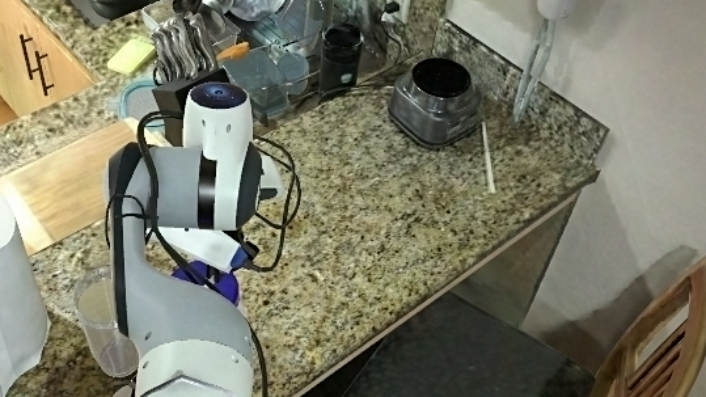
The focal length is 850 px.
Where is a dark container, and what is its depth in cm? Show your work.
Pixel: (427, 106)
Opposite edges: (403, 128), (471, 77)
Apparent size = √((471 - 403)² + (128 - 77)²) = 85 px
Real size ≈ 17.6 cm
Distance from the camera = focal length · real size / apparent size = 850 · 17.6 / 85 = 176.0 cm
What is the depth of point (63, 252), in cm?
154.5
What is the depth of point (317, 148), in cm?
175.9
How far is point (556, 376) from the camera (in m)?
1.79
